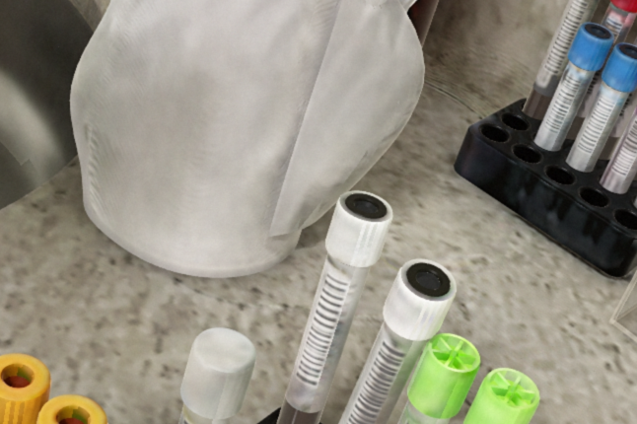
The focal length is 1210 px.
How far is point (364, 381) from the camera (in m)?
0.34
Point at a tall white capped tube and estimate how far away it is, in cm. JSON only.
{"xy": [351, 241], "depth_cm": 32.8}
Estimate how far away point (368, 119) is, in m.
0.43
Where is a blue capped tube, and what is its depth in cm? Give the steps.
Pixel: (574, 78)
Opposite edges: (544, 148), (600, 25)
Apparent span = √((600 − 544)² + (148 − 25)²) = 135 px
Real span ≈ 6.1 cm
Depth = focal length × real span / apparent span = 1210 × 6.1 / 135 = 54.7 cm
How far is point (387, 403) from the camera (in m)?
0.34
